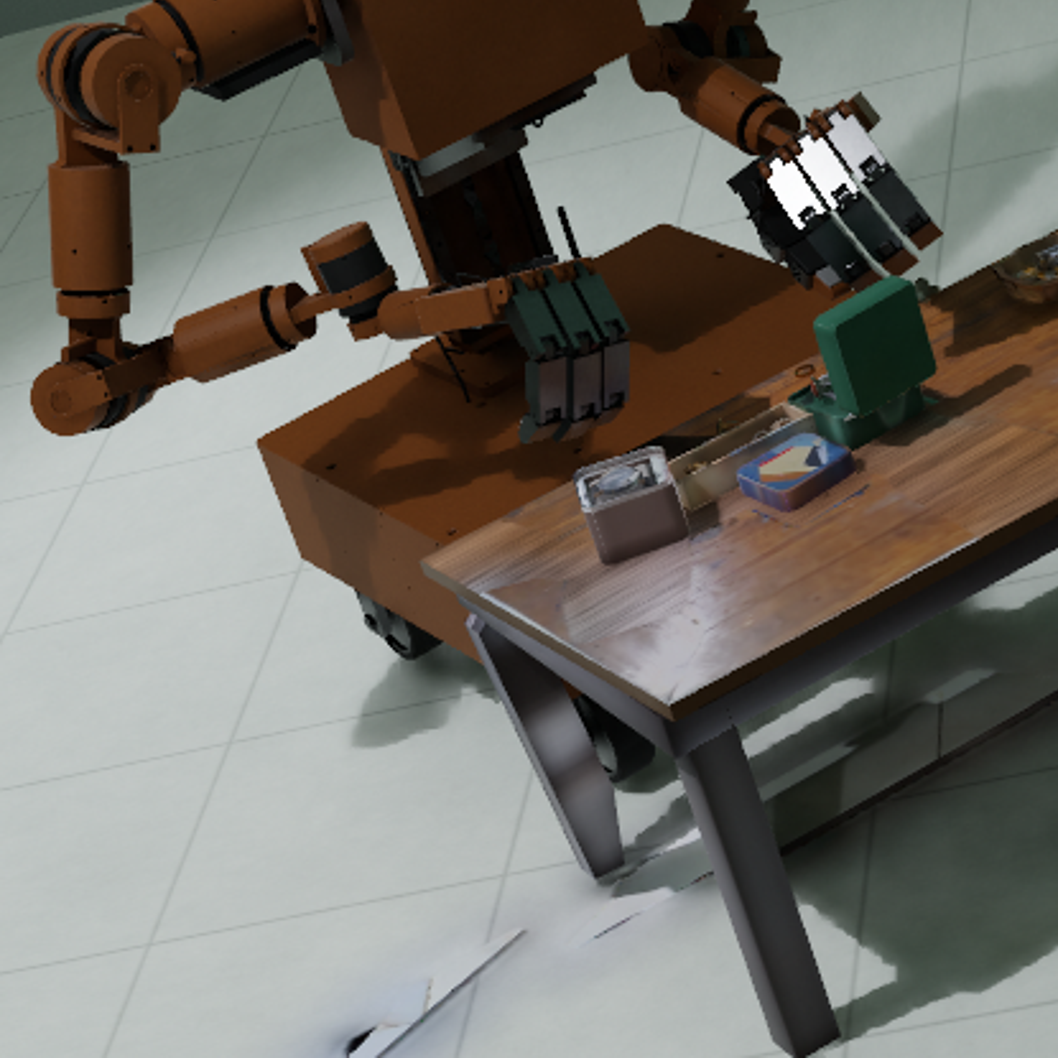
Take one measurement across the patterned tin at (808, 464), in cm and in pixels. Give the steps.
Actual size: about 10.0 cm
Edges: (752, 498), (843, 445)
Size in the image = sqrt((843 - 752)^2 + (498 - 445)^2) = 105 px
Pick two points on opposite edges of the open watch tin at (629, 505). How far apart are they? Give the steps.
Actual size: about 9.0 cm
Edges: (586, 520), (677, 490)
Size in the image = sqrt((677 - 586)^2 + (520 - 490)^2) = 96 px
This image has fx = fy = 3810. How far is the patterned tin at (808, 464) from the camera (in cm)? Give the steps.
Depth = focal length * actual size / size in the image = 3810 * 10.0 / 105 = 362.9 cm
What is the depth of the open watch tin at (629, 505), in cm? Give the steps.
Depth = focal length * actual size / size in the image = 3810 * 9.0 / 96 = 357.2 cm
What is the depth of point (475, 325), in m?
3.628
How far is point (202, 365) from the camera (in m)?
3.891
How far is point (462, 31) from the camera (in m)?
3.903
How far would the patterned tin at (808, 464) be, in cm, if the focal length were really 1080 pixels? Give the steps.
Depth = focal length * actual size / size in the image = 1080 * 10.0 / 105 = 102.9 cm
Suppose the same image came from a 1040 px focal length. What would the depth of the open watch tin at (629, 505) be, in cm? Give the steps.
Depth = focal length * actual size / size in the image = 1040 * 9.0 / 96 = 97.5 cm
